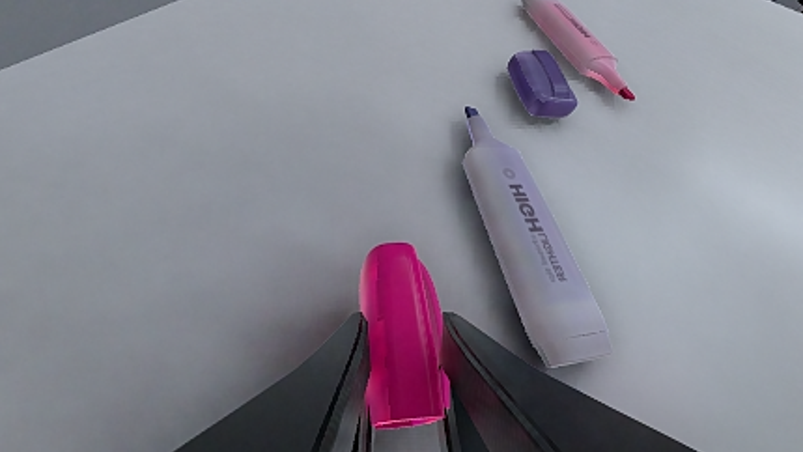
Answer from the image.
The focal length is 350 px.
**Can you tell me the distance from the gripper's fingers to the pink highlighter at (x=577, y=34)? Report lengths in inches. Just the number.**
8.5

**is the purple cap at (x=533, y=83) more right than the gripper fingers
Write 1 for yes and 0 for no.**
1

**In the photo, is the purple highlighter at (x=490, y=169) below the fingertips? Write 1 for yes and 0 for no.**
0

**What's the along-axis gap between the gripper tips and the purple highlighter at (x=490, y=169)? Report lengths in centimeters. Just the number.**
5.9

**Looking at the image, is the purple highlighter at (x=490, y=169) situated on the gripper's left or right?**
right

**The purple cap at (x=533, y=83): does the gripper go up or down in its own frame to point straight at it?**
up

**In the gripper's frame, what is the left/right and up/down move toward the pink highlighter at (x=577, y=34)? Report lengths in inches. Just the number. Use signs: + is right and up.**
4.5, 3.6

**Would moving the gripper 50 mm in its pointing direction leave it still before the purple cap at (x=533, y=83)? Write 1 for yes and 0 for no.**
1

